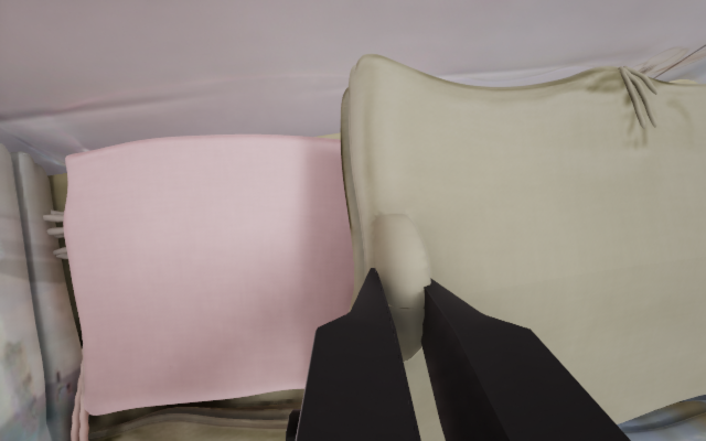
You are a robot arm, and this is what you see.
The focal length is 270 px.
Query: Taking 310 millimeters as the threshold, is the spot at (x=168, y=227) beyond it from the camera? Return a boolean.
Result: False
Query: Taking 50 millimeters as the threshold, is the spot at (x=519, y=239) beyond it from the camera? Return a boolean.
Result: True
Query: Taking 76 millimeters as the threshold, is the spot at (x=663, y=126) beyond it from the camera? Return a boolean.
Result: True
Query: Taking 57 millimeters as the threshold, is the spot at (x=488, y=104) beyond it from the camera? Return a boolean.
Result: True
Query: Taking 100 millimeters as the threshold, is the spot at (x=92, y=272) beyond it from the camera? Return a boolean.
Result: True
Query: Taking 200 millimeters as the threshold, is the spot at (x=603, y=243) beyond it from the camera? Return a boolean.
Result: False
